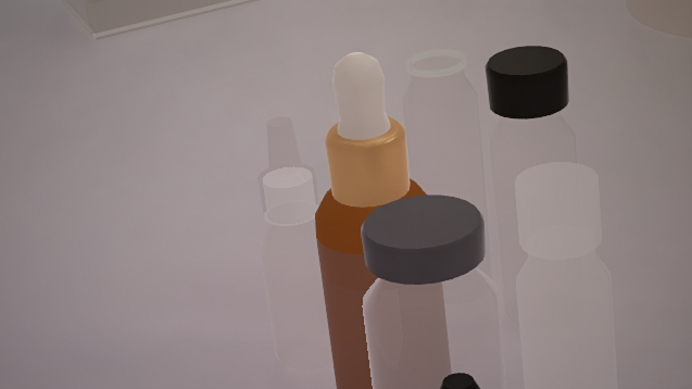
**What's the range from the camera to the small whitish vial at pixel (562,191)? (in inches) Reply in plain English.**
The small whitish vial at pixel (562,191) lies at roughly 14.9 inches from the camera.

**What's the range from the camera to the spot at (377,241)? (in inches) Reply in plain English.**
The spot at (377,241) lies at roughly 15.1 inches from the camera.

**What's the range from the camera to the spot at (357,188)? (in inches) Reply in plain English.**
The spot at (357,188) lies at roughly 16.4 inches from the camera.

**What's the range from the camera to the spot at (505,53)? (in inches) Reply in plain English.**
The spot at (505,53) lies at roughly 17.7 inches from the camera.

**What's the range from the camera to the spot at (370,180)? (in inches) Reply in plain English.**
The spot at (370,180) lies at roughly 16.4 inches from the camera.

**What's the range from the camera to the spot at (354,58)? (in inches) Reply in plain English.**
The spot at (354,58) lies at roughly 16.2 inches from the camera.

